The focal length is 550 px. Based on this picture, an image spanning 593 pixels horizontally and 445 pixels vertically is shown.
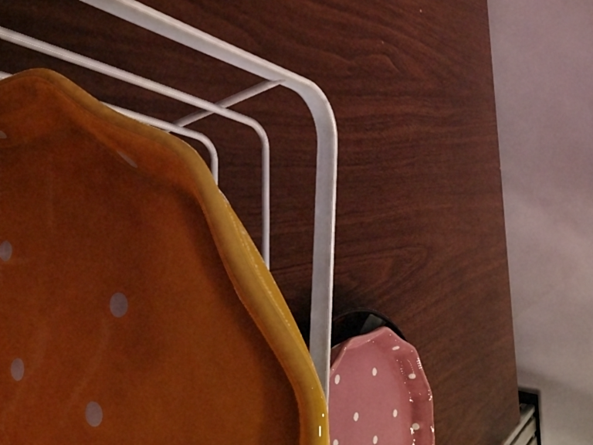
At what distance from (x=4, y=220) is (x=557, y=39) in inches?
31.80

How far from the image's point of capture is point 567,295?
80.2 cm

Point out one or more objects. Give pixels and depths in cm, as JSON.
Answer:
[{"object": "white wire dish rack", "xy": [201, 41], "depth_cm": 18.7}]

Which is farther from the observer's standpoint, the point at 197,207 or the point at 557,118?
the point at 557,118

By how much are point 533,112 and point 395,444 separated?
55.7 centimetres

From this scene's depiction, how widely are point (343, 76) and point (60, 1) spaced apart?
0.251 m

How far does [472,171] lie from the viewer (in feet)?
2.266

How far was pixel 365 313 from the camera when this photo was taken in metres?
0.427

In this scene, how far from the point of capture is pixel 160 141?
10.8cm

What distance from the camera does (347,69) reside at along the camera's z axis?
1.558 ft

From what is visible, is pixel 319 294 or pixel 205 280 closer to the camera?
pixel 205 280

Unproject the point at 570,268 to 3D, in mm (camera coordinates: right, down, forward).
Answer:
(393, 66, 797)

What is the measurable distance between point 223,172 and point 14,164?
0.663 ft

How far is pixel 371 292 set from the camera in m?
0.489

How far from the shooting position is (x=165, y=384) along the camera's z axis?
0.122 meters

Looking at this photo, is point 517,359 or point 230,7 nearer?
point 230,7

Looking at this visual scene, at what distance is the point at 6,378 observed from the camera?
0.149m

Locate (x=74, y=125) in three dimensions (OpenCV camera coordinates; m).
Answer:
(-0.056, -0.025, 0.140)
